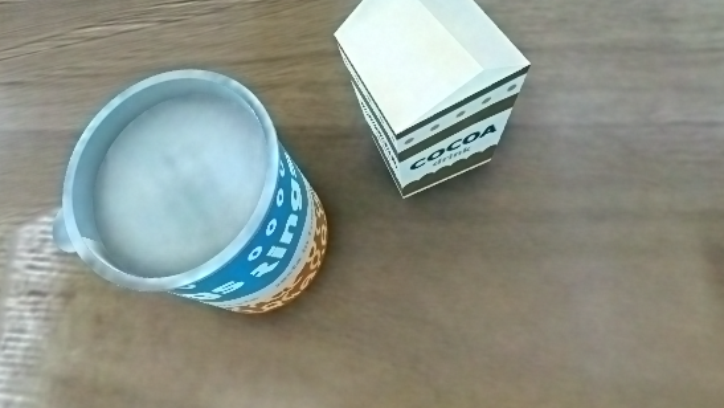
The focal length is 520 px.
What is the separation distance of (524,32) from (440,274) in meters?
0.11

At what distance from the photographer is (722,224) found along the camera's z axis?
21.0cm

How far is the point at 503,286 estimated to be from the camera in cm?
21.0

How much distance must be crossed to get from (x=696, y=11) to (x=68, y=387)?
300 mm

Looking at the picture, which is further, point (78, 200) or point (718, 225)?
point (718, 225)

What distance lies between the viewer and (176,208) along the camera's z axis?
150 millimetres

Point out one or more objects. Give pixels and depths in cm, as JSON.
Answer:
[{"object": "blue cylindrical container", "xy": [180, 163], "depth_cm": 15.4}]

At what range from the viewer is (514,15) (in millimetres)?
240

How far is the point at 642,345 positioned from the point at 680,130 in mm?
81

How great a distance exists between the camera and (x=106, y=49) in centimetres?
25.7

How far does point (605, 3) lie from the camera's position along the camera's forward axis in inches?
9.36

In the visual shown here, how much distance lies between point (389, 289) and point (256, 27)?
5.58 inches

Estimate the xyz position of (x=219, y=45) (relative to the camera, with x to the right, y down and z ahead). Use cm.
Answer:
(-7.6, -8.2, 25.1)

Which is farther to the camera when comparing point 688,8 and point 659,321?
point 688,8

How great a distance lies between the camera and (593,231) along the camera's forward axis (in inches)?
8.39

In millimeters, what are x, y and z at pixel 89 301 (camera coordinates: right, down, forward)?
(-120, 40, 221)

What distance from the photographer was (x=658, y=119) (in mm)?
222

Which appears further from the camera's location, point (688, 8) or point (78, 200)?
point (688, 8)
